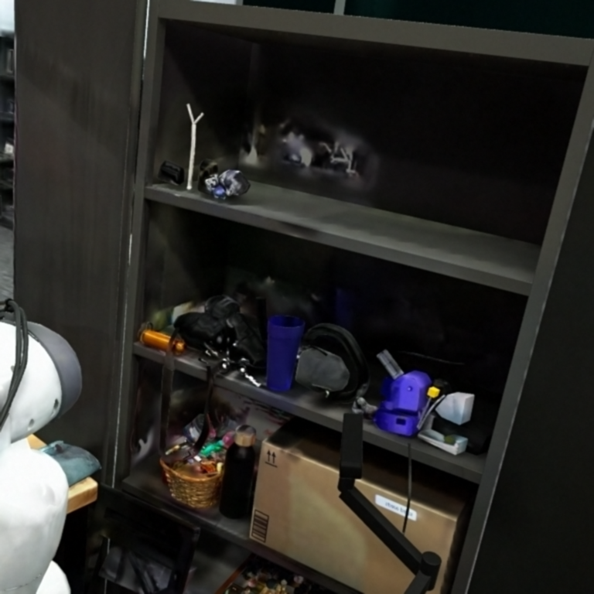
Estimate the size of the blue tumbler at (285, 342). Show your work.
Actual size ≈ 16.8 cm
Opposite edges: (284, 390), (286, 315)
Size in the image = √((286 - 284)² + (390 - 315)²) = 75 px
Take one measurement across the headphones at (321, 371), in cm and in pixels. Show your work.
Actual size ≈ 11.7 cm
Opposite edges: (298, 360), (347, 384)
Size in the image = √((347 - 298)² + (384 - 360)²) = 55 px
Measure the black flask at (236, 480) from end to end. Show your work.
Actual size ≈ 24.1 cm
Opposite edges: (231, 518), (245, 424)
Size in the image = √((245 - 231)² + (518 - 424)²) = 95 px
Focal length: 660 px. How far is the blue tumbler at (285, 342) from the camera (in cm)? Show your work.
Depth = focal length · actual size / size in the image = 660 · 16.8 / 75 = 147.8 cm
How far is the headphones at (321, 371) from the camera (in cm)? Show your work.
Depth = focal length · actual size / size in the image = 660 · 11.7 / 55 = 140.4 cm
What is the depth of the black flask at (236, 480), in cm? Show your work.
Depth = focal length · actual size / size in the image = 660 · 24.1 / 95 = 167.4 cm
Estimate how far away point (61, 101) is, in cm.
156.1
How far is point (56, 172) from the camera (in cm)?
161.4
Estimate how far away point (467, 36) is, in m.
1.12
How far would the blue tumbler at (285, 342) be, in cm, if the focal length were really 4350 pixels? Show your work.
Depth = focal length · actual size / size in the image = 4350 · 16.8 / 75 = 974.4 cm
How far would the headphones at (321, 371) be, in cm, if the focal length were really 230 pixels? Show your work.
Depth = focal length · actual size / size in the image = 230 · 11.7 / 55 = 48.9 cm
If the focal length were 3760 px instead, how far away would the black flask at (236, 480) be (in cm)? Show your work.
Depth = focal length · actual size / size in the image = 3760 · 24.1 / 95 = 953.9 cm
